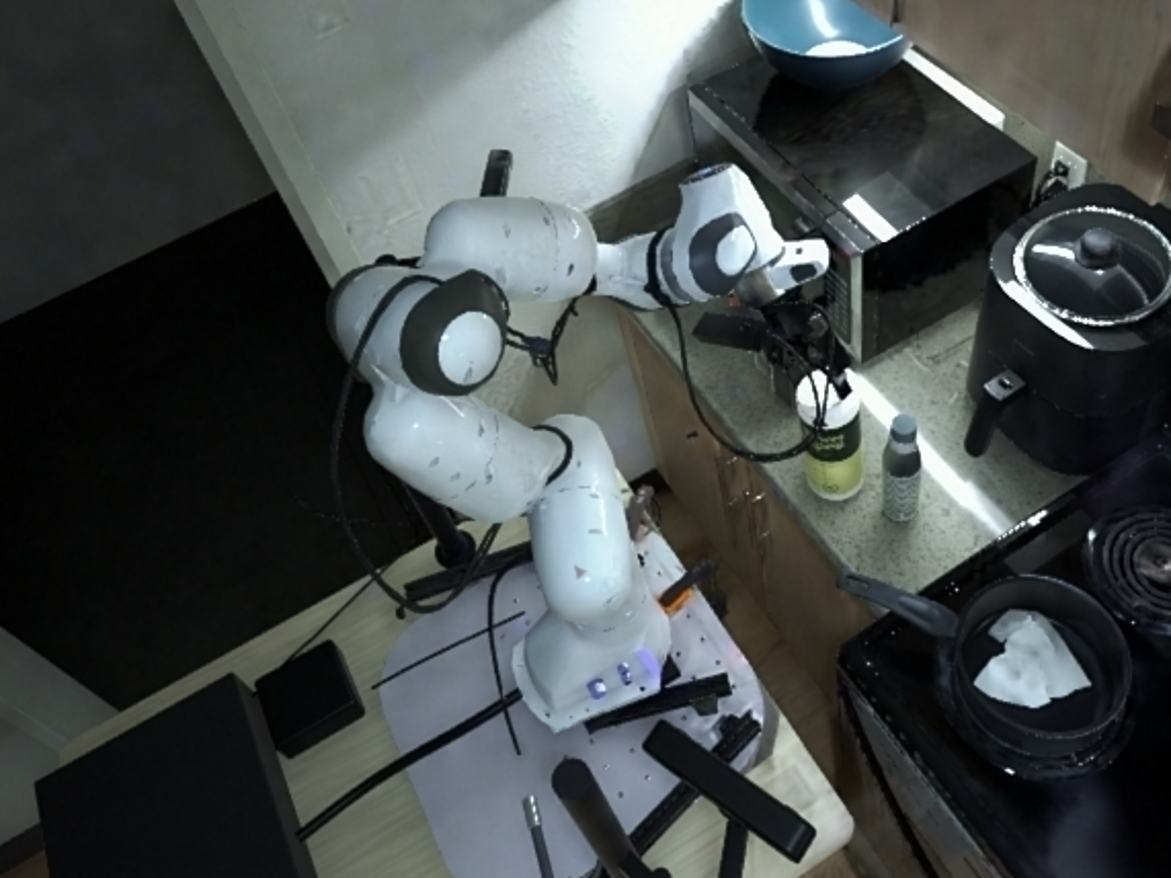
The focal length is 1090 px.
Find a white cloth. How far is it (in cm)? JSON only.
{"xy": [1020, 669], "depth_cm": 131.8}
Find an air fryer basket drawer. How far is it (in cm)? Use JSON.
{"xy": [1053, 440], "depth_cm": 150.4}
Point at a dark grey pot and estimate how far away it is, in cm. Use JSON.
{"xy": [1083, 708], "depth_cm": 128.9}
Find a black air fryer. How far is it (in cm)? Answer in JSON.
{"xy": [1042, 353], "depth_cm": 142.1}
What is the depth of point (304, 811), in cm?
145.6
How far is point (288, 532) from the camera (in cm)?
273.5
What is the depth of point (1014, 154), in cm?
159.9
